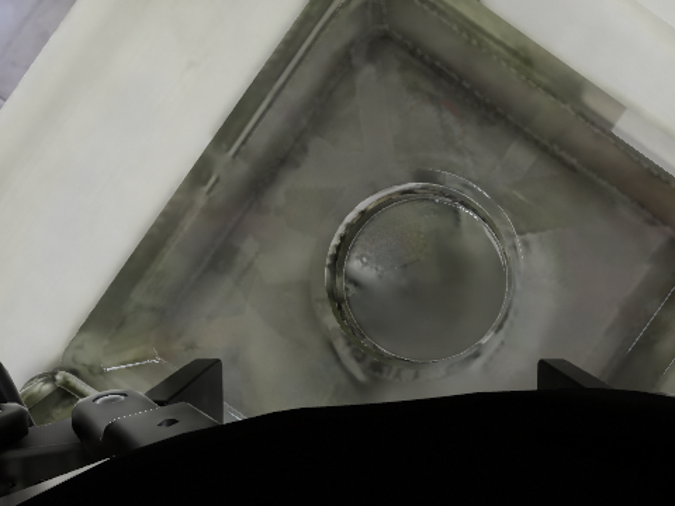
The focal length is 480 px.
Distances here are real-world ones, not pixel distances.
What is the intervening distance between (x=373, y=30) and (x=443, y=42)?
0.108 ft

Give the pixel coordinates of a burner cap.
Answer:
(401, 256)

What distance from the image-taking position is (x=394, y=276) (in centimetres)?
18.7

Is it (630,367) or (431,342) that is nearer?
(431,342)

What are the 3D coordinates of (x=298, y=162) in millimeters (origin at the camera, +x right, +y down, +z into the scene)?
(-17, -41, 221)

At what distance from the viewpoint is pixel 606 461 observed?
0.019 metres

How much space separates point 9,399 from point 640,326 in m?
0.231

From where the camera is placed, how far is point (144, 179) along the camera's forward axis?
0.206m

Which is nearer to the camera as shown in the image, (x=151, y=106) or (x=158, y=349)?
(x=151, y=106)

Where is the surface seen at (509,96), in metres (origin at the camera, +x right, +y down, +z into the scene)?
(0.075, -0.068, 0.207)

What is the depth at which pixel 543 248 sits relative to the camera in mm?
215

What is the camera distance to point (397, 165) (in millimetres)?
218

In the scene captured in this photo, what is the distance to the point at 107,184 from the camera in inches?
8.08

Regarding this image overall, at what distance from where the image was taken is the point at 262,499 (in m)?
0.020

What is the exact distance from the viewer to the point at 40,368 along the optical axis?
0.686 ft

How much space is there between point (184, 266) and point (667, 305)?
214mm

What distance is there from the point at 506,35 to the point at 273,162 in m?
0.112

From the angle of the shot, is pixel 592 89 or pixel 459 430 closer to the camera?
pixel 459 430
